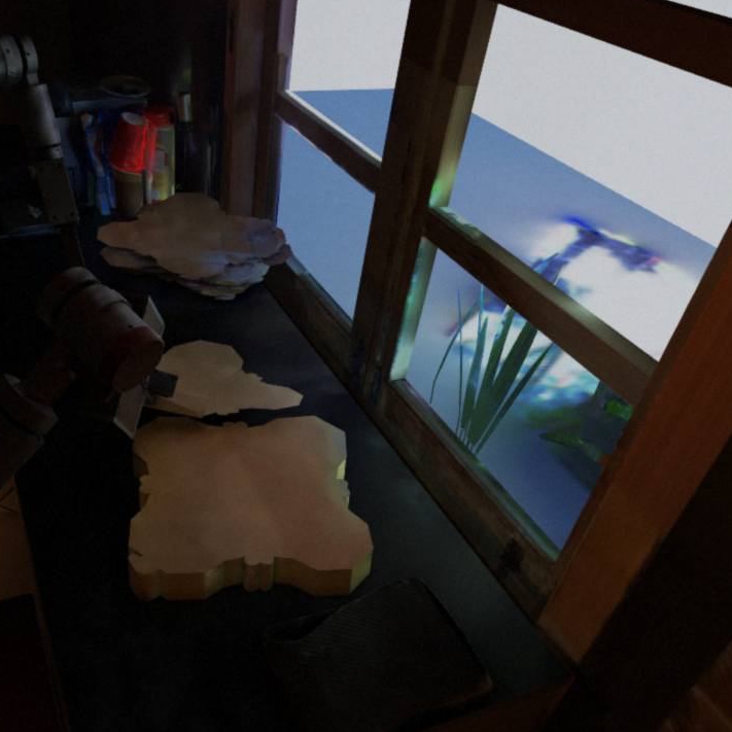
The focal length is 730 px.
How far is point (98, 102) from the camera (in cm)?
157.8
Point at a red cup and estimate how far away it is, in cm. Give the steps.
Location: (126, 155)
Endpoints: (124, 169), (141, 116)
Span in the image = sqrt((141 - 124)^2 + (169 - 116)^2) = 56 px
Actual span ≈ 11.7 cm
Distance from the camera = focal length * actual span / span in the image = 730 * 11.7 / 56 = 152.5 cm
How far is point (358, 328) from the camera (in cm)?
138.0
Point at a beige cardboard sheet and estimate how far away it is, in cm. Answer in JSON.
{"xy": [202, 372], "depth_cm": 120.3}
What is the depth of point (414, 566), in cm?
95.2
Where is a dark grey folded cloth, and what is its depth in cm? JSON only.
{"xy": [352, 672], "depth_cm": 80.5}
